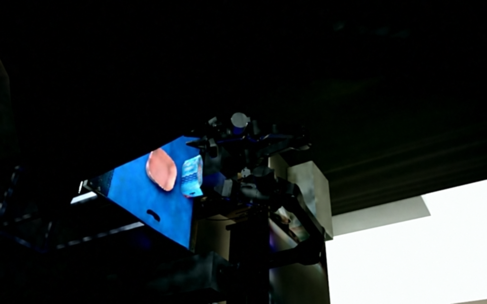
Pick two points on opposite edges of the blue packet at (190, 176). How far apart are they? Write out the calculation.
True size ≈ 7.6 cm
Opposite edges: (181, 176), (202, 176)
Size in pixels = 202 − 181 = 21 px
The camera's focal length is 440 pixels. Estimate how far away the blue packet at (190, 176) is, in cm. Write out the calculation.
Depth = focal length × true size ÷ size in pixels = 440 × 7.6 ÷ 21 = 159.2 cm
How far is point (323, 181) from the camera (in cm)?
256.6
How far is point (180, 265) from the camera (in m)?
1.693
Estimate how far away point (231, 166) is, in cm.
191.7
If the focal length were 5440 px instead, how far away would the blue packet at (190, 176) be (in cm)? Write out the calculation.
Depth = focal length × true size ÷ size in pixels = 5440 × 7.6 ÷ 21 = 1968.8 cm
